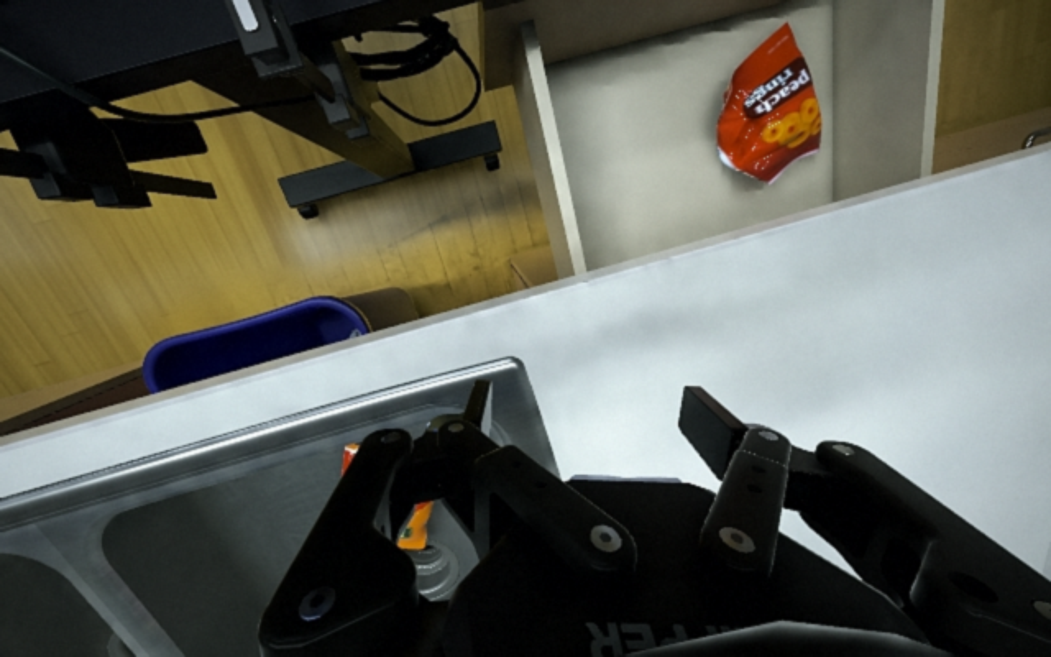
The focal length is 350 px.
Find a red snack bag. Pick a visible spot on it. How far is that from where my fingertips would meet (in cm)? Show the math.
Where the fingertips would meet: pixel (581, 391), depth ≈ 16.8 cm
Red snack bag: pixel (767, 81), depth ≈ 36.8 cm
Forward = object depth - fingertip depth = 36.8 - 16.8 = 20.0 cm
Right of the fingertips ≈ 23.0 cm
Down from the fingertips ≈ -29.2 cm
Total distance = √(forward² + right² + down²) = √(20.0² + 23.0² + (-29.2)²) = 42.2 cm
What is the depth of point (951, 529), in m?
0.076
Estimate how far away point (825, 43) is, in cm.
39.5
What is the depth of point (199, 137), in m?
0.350
